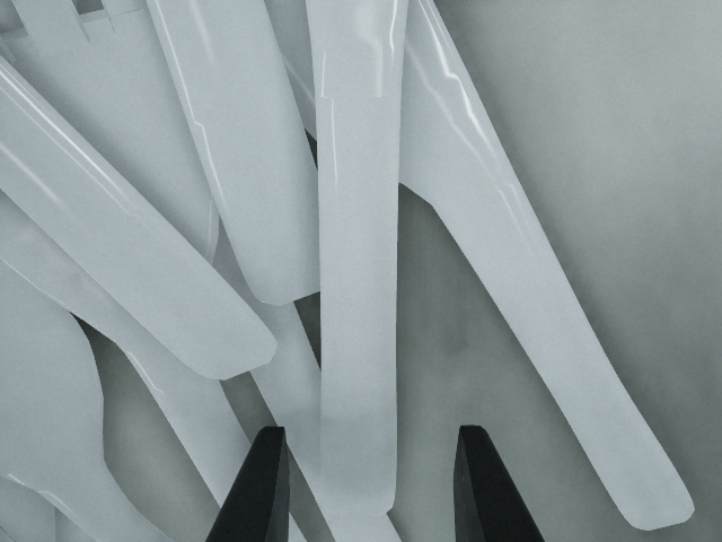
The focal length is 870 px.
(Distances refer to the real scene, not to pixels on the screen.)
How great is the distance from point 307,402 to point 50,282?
0.041m

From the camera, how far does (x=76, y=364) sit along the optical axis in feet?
0.350

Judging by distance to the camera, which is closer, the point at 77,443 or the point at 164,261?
the point at 164,261

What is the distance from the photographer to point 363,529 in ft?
0.480

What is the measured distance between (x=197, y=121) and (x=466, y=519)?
0.062m

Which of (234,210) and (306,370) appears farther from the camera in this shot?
(306,370)

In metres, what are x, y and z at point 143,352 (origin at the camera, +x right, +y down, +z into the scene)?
(-0.026, 0.010, 0.102)

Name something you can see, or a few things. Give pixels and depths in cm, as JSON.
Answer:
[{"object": "white knife", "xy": [514, 245], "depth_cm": 10.1}]

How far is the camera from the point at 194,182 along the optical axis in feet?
0.300

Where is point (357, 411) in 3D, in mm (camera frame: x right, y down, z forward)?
(-1, 19, 118)

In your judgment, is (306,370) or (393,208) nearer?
(393,208)

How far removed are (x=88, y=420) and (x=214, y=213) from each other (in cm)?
3.7

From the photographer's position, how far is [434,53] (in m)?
0.084

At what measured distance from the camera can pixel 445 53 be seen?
8.4cm

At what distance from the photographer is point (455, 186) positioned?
0.313 feet

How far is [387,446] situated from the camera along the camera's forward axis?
12.6 centimetres

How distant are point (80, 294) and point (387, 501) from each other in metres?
0.065

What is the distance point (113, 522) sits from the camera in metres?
0.123
